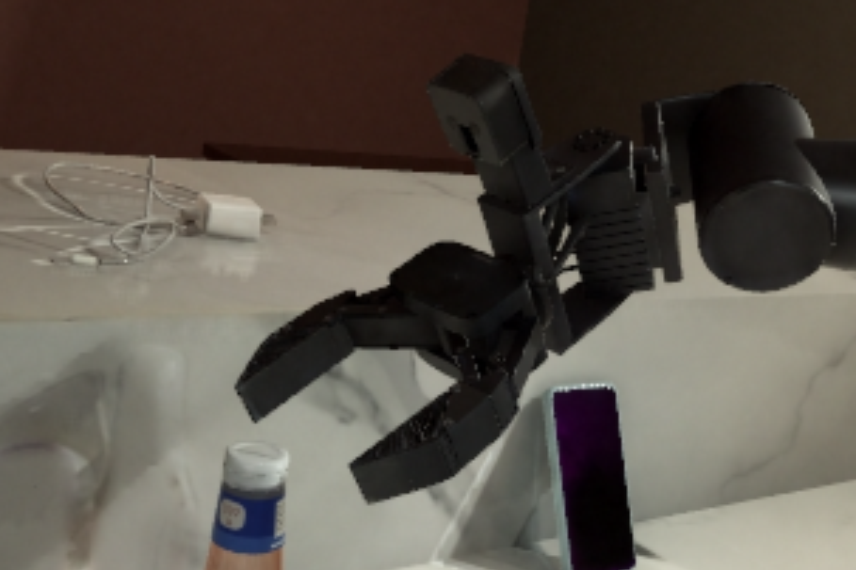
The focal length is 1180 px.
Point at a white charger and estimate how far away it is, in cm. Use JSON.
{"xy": [230, 213], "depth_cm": 92.0}
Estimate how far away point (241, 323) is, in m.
0.76
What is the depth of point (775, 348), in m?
1.12
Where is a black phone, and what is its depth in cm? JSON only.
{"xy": [583, 509], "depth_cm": 94.4}
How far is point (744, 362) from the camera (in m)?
1.10
